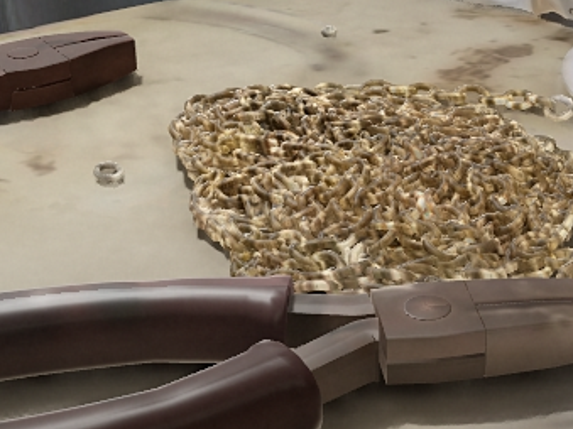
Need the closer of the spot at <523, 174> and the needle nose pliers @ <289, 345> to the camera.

The needle nose pliers @ <289, 345>.

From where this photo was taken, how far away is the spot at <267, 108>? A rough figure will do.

11 in.

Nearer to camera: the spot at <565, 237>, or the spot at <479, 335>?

The spot at <479, 335>.

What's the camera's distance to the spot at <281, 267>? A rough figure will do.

10 in.

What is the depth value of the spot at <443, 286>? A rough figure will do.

9 in.

